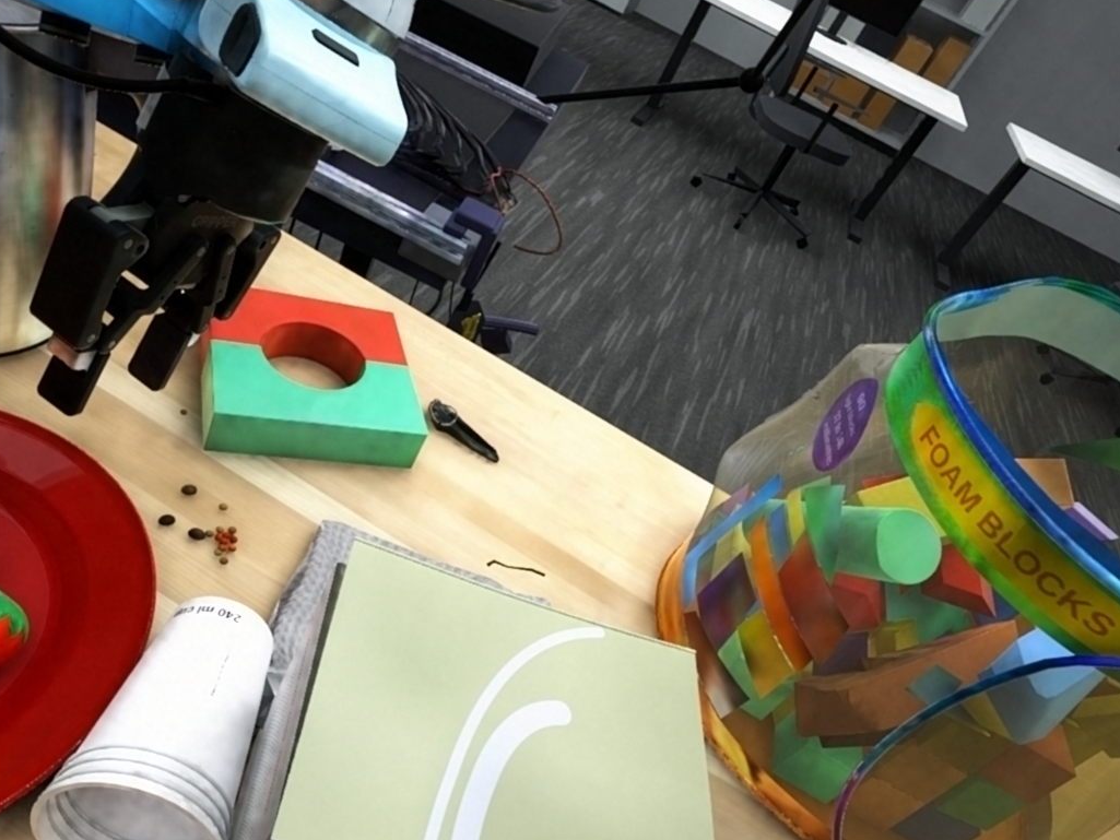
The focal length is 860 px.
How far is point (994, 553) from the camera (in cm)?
37.4
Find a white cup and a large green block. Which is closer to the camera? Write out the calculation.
White cup: at (171, 832), depth ≈ 39.1 cm
Large green block: at (388, 420), depth ≈ 61.3 cm
Comparison: 39.1 < 61.3
Answer: white cup
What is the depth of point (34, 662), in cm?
42.6
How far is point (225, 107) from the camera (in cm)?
34.9
